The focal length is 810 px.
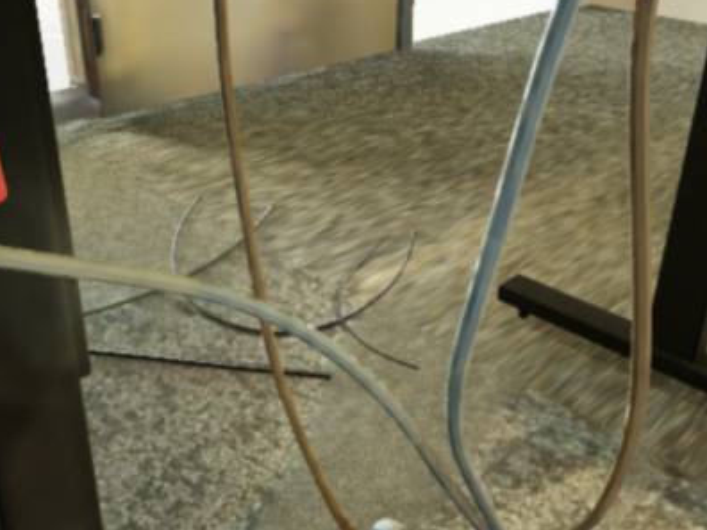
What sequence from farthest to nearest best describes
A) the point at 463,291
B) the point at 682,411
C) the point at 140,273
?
the point at 463,291 → the point at 682,411 → the point at 140,273

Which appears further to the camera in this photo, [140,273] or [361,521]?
[361,521]

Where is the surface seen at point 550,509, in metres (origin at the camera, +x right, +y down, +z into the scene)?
(0.251, 0.311, 1.028)

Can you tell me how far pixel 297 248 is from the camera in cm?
164.6

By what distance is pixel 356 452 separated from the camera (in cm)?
111.7

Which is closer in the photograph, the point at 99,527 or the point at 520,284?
the point at 99,527

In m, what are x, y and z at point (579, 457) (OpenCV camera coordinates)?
(0.311, 0.265, 1.112)

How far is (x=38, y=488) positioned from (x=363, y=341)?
3.191 ft

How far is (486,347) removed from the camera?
1.34 m

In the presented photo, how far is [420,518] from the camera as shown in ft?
3.32

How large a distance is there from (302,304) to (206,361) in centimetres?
22.9

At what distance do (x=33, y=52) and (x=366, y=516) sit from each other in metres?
0.81

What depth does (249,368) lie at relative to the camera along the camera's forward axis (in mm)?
1271

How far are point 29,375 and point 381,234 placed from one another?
135.9 centimetres

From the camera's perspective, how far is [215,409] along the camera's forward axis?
119.4 centimetres

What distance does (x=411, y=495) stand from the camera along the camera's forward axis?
1047mm

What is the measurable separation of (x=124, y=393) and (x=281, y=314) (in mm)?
1083

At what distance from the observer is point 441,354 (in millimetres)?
1325

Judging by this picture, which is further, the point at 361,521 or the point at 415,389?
the point at 415,389

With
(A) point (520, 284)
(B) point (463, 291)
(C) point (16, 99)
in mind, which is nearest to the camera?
(C) point (16, 99)

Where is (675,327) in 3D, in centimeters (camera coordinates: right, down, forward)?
(48.0, 9.3, 119.5)

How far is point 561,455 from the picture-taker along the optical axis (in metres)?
1.11

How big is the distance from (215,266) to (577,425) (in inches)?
29.70
